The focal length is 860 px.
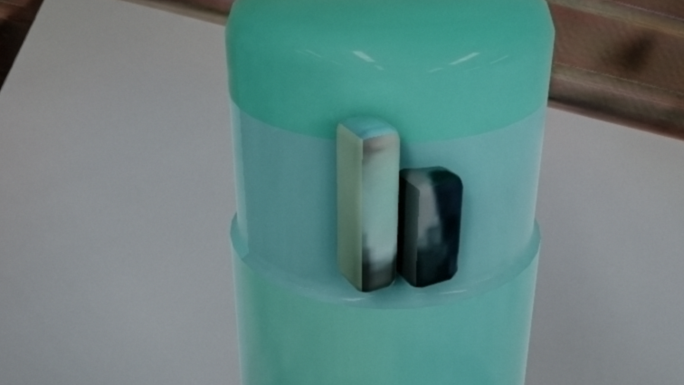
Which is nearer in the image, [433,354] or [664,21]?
[433,354]

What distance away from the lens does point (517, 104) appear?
147 millimetres

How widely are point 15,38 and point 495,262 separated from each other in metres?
0.574

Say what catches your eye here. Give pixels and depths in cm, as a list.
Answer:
- teal water bottle [433,303]: 15.5 cm

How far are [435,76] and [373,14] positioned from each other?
0.015 m

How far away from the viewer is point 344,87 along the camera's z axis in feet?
0.453

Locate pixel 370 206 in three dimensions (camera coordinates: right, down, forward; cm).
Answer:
(0.4, 0.2, 13.6)

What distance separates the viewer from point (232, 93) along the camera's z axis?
0.158 meters

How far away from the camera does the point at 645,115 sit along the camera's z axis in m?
0.721

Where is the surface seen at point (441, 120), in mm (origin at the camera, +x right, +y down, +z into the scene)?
(16, -12, 140)

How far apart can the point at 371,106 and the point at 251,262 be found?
0.150 feet

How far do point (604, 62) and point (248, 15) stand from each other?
0.583 m

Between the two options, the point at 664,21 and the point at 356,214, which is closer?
the point at 356,214

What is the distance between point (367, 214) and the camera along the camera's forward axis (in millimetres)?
136

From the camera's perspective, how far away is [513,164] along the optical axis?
153 millimetres

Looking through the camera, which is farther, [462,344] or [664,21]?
[664,21]

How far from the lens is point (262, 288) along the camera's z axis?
164 millimetres

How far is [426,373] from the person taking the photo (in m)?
0.161
